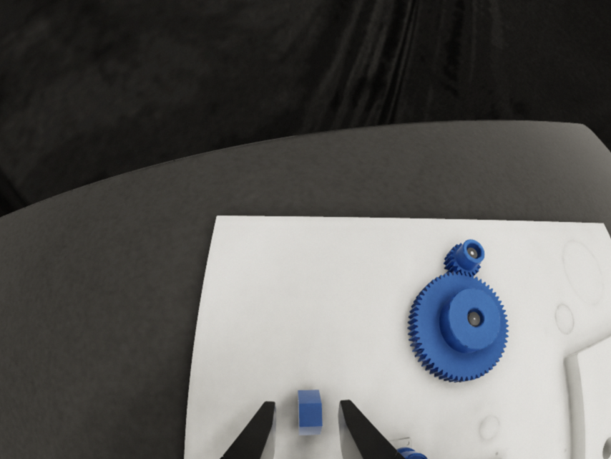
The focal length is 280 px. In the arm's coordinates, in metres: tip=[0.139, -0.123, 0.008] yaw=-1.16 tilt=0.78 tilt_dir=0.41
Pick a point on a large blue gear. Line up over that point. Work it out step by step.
Large blue gear: at (438, 349)
Spot straight below the gripper: (305, 407)
Offset right in the image ≈ 0.066 m
Offset up in the image ≈ 0.022 m
Image right, in the arm's axes = (cos(yaw), sin(yaw)) = (cos(-1.16), sin(-1.16)) = (0.399, -0.917)
Image up, in the arm's axes = (-sin(yaw), cos(yaw)) = (0.917, 0.399)
Move = offset right × image right + offset up × image up = 0.066 × (0.399, -0.917) + 0.022 × (0.917, 0.399) = (0.047, -0.052) m
New position = tip + move = (0.139, -0.123) + (0.047, -0.052) = (0.186, -0.175) m
Distance to move = √(0.047² + (-0.052)²) = 0.070 m
Lined up already (within 0.02 m)? 0.070 ≥ 0.02, so no
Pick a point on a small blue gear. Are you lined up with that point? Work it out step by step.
Small blue gear: at (459, 262)
Spot straight below the gripper: (305, 407)
Offset right in the image ≈ 0.090 m
Offset up in the image ≈ 0.069 m
Image right, in the arm's axes = (cos(yaw), sin(yaw)) = (cos(-1.16), sin(-1.16)) = (0.399, -0.917)
Image up, in the arm's axes = (-sin(yaw), cos(yaw)) = (0.917, 0.399)
Move = offset right × image right + offset up × image up = 0.090 × (0.399, -0.917) + 0.069 × (0.917, 0.399) = (0.099, -0.055) m
New position = tip + move = (0.139, -0.123) + (0.099, -0.055) = (0.238, -0.178) m
Distance to move = √(0.099² + (-0.055)²) = 0.113 m
Lined up (within 0.02 m)? 0.113 ≥ 0.02, so no
